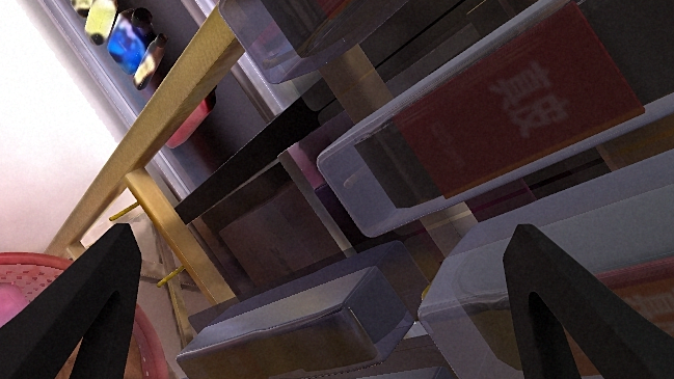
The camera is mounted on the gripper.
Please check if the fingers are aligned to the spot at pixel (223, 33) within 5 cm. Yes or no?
No
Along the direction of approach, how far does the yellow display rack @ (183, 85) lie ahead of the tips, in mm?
Still 241 mm.
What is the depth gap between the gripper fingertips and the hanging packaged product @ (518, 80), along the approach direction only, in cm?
The hanging packaged product @ (518, 80): 5.9 cm.
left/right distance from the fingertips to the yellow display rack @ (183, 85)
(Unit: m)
0.098 m left, more or less.
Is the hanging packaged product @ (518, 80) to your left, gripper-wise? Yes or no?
No
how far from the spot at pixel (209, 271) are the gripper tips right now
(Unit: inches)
Approximately 16.8 in.
